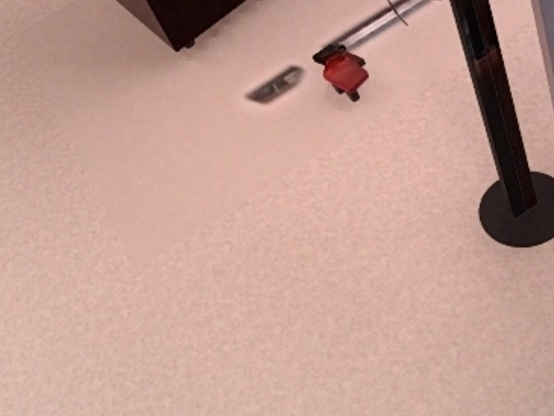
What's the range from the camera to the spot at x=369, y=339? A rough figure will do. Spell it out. two hundred three centimetres
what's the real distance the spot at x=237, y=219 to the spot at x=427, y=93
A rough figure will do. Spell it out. fifty-four centimetres
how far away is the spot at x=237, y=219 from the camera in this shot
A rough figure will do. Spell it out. two hundred thirty-three centimetres
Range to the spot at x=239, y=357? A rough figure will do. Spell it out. two hundred eleven centimetres
